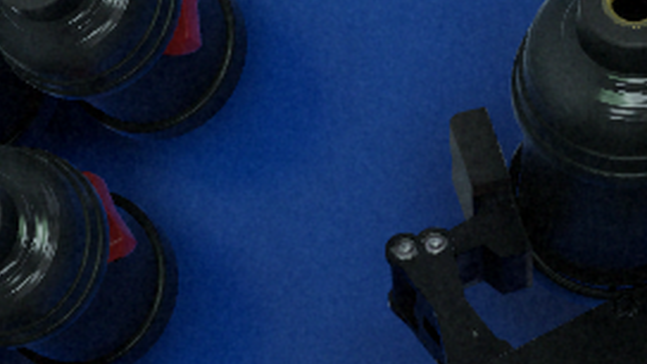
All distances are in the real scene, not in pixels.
The direct distance between point (217, 155) and point (545, 348) works out to 136 mm.
The direct distance between point (65, 231) and point (315, 24) works out to 87 mm.
The direct distance between point (67, 86) and point (224, 155) works out to 53 mm.
